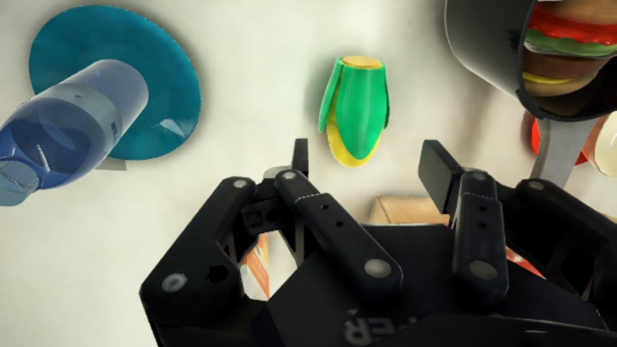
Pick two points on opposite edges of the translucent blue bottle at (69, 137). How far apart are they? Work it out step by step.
Real size ≈ 4.0 cm
Edges: (43, 91), (89, 172)
Apparent size = √((89 - 43)² + (172 - 91)²) = 93 px
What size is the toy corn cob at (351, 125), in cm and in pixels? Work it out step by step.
Real size ≈ 7.3 cm
Edges: (344, 165), (366, 56)
Apparent size = √((366 - 344)² + (165 - 56)²) = 111 px
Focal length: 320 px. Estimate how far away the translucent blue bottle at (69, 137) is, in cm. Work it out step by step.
Depth = focal length · real size / apparent size = 320 · 4.0 / 93 = 13.8 cm
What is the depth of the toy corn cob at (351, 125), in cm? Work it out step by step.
Depth = focal length · real size / apparent size = 320 · 7.3 / 111 = 21.0 cm
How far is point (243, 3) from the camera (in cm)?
20.0
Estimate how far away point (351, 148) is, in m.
0.211
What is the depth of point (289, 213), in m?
0.127
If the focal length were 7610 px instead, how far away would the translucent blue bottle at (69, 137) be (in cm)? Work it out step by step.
Depth = focal length · real size / apparent size = 7610 · 4.0 / 93 = 327.3 cm
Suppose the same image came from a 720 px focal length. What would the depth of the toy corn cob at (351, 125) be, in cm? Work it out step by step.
Depth = focal length · real size / apparent size = 720 · 7.3 / 111 = 47.4 cm
